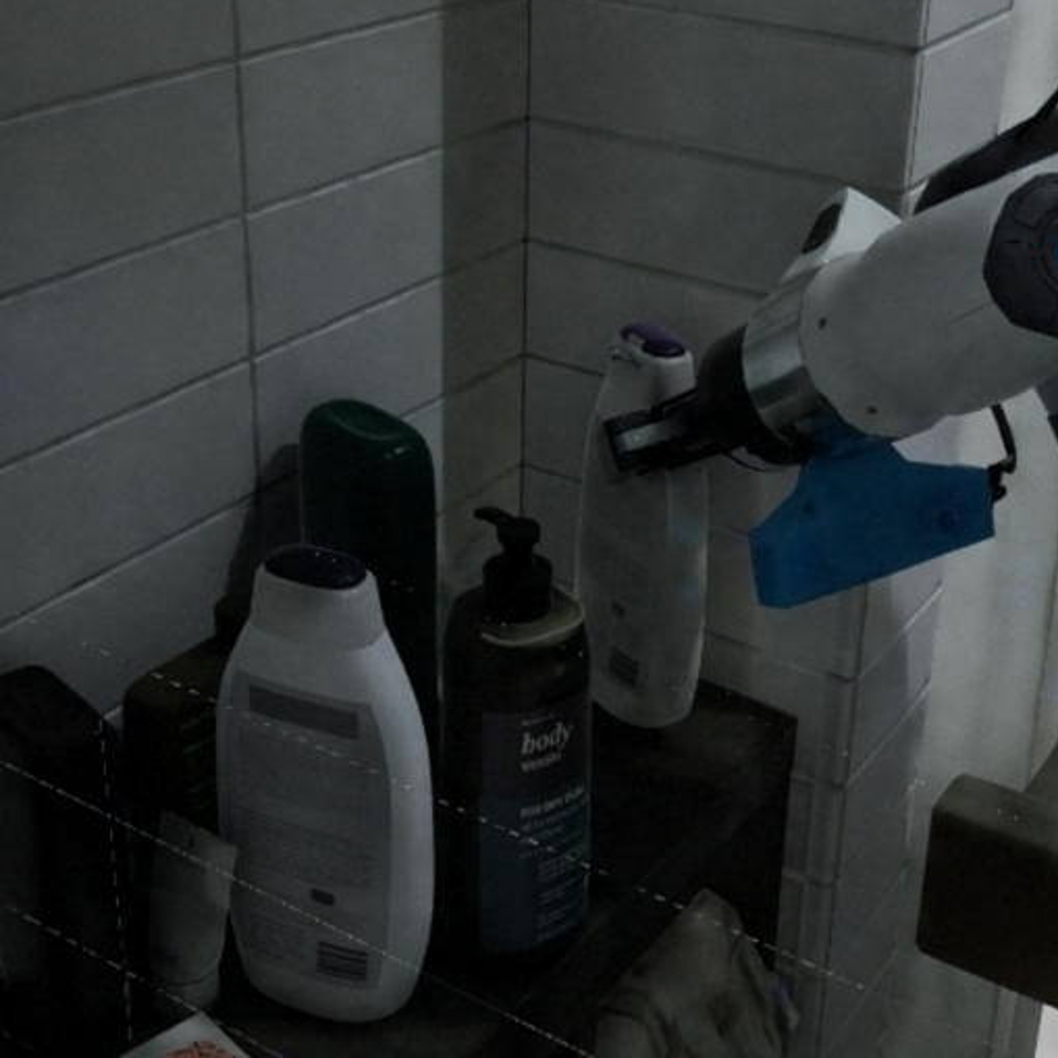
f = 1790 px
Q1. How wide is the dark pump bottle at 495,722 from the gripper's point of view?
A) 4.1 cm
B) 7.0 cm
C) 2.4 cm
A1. B

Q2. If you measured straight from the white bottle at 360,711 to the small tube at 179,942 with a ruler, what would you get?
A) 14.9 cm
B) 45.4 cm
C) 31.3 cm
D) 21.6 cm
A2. A

